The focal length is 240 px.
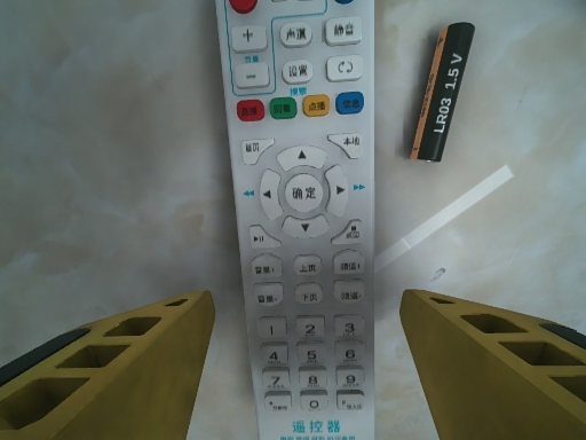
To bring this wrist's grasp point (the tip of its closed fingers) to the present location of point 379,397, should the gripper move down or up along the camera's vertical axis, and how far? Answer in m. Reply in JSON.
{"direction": "down", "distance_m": 0.057}

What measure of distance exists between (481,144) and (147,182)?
0.135 metres

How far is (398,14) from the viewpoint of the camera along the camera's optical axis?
8.4 centimetres

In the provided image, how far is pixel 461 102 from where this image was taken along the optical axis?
8.9cm

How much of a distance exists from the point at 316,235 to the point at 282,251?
14 millimetres

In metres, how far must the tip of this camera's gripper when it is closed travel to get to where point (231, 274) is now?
0.037

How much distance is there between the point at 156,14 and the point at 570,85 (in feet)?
0.502

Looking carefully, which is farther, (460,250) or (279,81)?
(460,250)

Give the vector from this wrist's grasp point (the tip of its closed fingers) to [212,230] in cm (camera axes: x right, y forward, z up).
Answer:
(-4.0, 1.2, 2.6)

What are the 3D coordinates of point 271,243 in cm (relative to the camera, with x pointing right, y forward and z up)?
(-0.7, 8.1, -0.8)

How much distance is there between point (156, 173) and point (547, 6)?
6.11 inches

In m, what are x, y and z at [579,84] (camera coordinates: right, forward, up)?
(0.104, 0.087, 0.049)

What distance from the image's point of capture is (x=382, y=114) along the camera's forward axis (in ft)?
0.299

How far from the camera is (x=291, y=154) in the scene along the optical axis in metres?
0.076

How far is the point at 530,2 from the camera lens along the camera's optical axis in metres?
0.082

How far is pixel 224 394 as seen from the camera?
0.122m

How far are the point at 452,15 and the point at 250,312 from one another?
0.128 m

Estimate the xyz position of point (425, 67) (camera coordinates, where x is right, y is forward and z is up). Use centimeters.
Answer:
(4.8, 8.7, 5.6)

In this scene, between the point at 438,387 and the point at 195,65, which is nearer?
the point at 438,387

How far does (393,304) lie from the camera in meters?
0.108

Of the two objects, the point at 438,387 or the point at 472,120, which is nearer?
the point at 438,387

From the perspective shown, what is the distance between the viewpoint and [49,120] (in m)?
0.096

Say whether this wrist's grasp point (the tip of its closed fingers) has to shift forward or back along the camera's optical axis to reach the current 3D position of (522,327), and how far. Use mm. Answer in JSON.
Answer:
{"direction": "back", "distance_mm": 34}

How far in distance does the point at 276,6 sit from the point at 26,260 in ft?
0.487

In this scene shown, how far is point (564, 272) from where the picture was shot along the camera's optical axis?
102 millimetres
